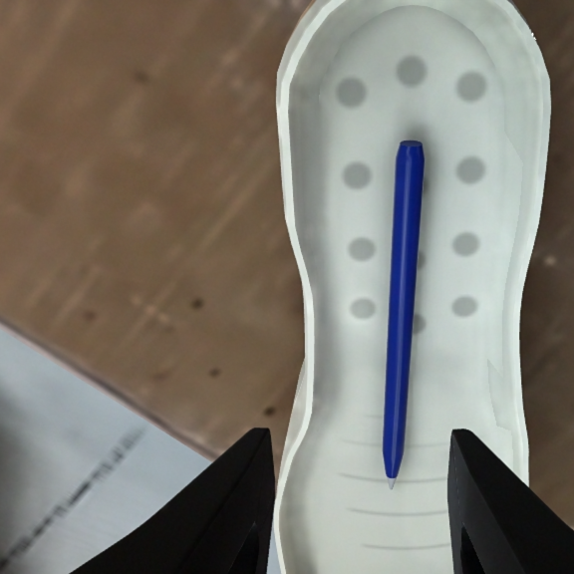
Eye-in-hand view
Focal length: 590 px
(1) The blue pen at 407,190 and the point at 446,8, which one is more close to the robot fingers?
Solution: the blue pen
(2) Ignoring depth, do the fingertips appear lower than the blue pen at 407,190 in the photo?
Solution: yes
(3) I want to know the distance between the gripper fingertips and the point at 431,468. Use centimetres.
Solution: 13.1 centimetres
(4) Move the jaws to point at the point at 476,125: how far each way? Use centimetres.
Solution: 3.0 centimetres right, 3.8 centimetres up
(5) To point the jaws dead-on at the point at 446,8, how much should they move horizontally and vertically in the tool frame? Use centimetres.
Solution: 2.0 centimetres right, 6.6 centimetres up
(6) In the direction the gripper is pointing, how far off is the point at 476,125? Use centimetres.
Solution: 8.5 centimetres
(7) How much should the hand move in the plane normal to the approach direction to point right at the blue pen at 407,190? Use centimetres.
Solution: 1.1 centimetres right, 2.2 centimetres up
